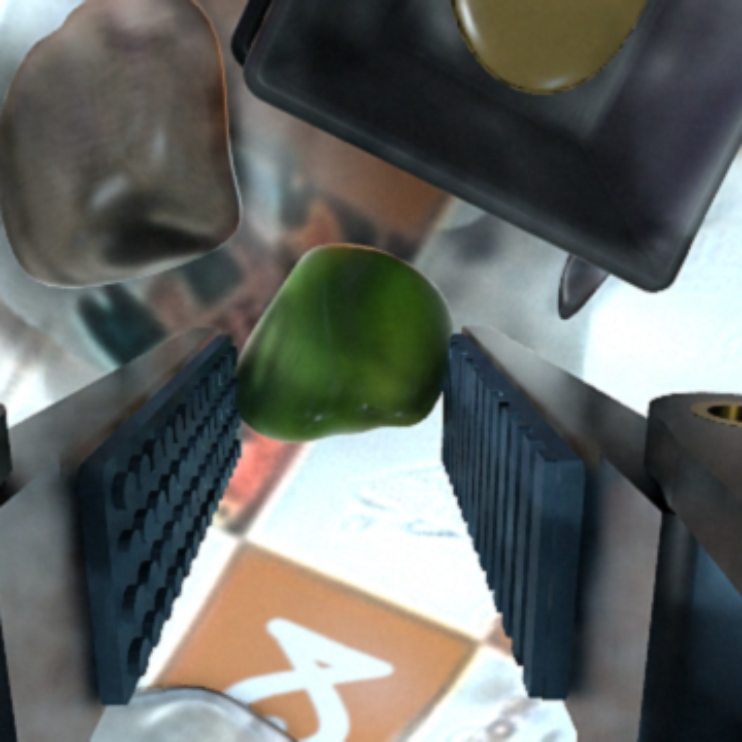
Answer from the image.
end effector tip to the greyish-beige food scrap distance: 60 mm.
